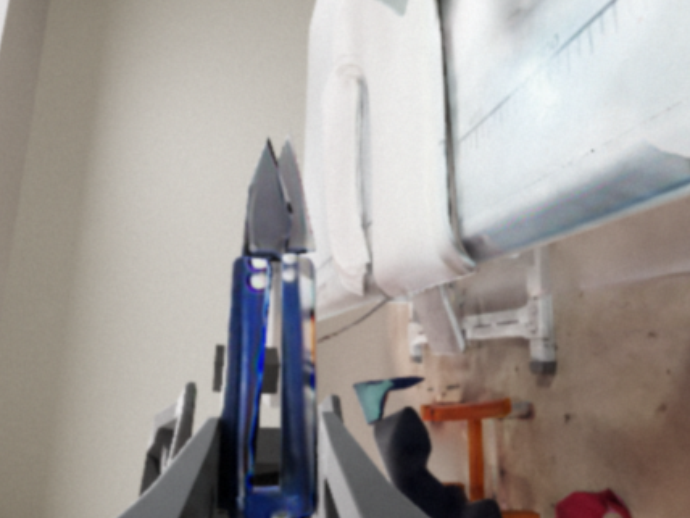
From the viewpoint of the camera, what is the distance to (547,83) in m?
0.19

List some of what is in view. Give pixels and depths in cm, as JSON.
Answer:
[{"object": "large fabric panel", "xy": [419, 199], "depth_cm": 26.7}]

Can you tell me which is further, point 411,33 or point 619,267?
point 619,267

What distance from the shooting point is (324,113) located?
0.58 meters

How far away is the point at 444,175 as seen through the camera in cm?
24.2

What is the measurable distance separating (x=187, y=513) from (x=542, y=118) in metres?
0.18

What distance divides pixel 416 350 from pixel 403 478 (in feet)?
2.72

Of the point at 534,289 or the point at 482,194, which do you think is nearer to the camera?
the point at 482,194

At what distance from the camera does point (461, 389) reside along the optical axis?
171.2 centimetres

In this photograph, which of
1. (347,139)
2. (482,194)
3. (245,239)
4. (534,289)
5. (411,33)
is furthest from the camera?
(534,289)

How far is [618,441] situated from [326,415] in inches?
47.19

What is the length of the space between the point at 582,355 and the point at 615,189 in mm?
1170

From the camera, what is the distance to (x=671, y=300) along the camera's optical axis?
3.268ft

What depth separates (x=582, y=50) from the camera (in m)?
0.17

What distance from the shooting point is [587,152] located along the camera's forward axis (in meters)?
0.17

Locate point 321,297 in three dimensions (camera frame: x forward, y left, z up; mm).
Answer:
(557, 32, -48)

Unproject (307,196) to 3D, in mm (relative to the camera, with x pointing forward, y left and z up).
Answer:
(722, 65, 99)

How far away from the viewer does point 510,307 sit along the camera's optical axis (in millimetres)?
1486
